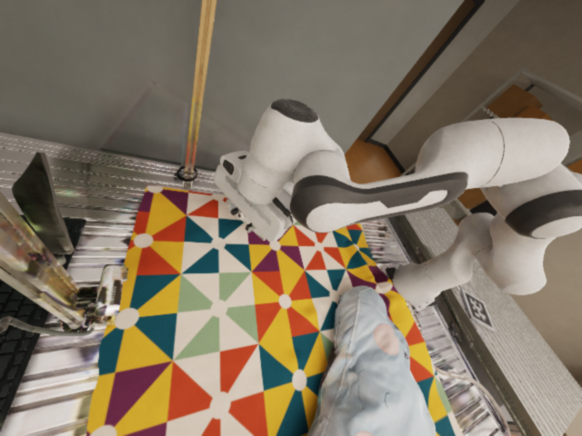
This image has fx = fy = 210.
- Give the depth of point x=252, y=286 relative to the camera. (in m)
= 0.600
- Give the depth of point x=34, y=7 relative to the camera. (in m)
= 0.407
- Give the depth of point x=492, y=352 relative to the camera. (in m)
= 1.048
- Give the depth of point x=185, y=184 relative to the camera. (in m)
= 0.701
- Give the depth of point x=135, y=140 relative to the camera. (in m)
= 0.664
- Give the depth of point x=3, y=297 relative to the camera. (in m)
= 0.370
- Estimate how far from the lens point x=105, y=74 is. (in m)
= 0.513
